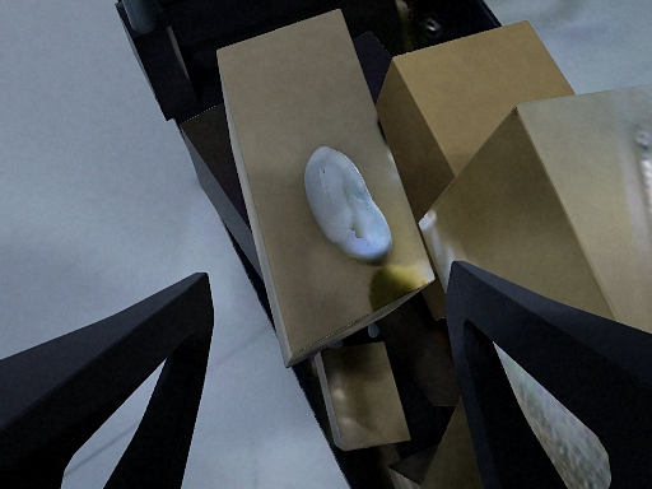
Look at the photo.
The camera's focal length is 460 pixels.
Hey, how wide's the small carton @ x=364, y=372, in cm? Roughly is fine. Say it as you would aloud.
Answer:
Six centimetres
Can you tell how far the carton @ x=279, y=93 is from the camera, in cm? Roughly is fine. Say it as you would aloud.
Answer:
Twenty-four centimetres
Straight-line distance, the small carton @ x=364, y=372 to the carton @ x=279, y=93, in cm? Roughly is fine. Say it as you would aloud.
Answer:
Twenty-one centimetres
